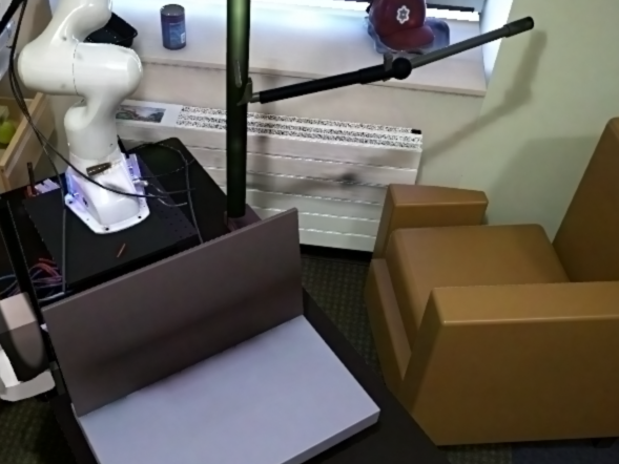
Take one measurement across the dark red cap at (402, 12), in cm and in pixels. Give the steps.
Real size ≈ 16.6 cm
Opposite edges: (372, 23), (425, 5)
Size in pixels = √((425 − 372)² + (23 − 5)²) = 56 px
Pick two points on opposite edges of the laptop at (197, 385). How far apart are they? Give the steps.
Real size ≈ 47.5 cm
Opposite edges: (83, 432), (319, 335)
Size in pixels = √((319 − 83)² + (432 − 335)²) = 255 px
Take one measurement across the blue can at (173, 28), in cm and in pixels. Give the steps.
Real size ≈ 13.4 cm
Opposite edges: (172, 4), (174, 50)
Size in pixels = √((174 − 172)² + (50 − 4)²) = 46 px
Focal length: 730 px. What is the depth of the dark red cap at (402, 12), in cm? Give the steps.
Distance = focal length × real size ÷ size in pixels = 730 × 16.6 ÷ 56 = 216.4 cm
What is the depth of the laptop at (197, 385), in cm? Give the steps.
Distance = focal length × real size ÷ size in pixels = 730 × 47.5 ÷ 255 = 136.0 cm
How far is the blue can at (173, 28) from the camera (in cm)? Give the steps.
Distance = focal length × real size ÷ size in pixels = 730 × 13.4 ÷ 46 = 212.7 cm
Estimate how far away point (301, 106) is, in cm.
228.6
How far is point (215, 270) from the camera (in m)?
1.28
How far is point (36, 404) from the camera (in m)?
2.30
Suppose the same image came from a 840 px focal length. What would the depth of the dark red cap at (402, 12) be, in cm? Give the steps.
Distance = focal length × real size ÷ size in pixels = 840 × 16.6 ÷ 56 = 249.0 cm
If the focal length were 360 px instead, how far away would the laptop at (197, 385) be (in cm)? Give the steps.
Distance = focal length × real size ÷ size in pixels = 360 × 47.5 ÷ 255 = 67.1 cm
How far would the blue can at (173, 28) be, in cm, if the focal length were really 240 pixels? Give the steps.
Distance = focal length × real size ÷ size in pixels = 240 × 13.4 ÷ 46 = 69.9 cm
